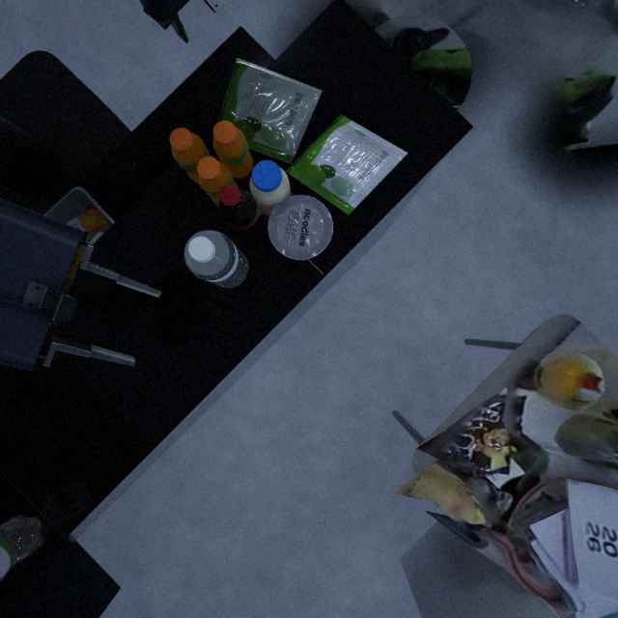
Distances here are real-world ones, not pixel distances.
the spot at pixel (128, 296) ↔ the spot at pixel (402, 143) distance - 51.9 cm
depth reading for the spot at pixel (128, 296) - 90.2 cm
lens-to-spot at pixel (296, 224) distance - 79.4 cm
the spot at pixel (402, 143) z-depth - 90.7 cm
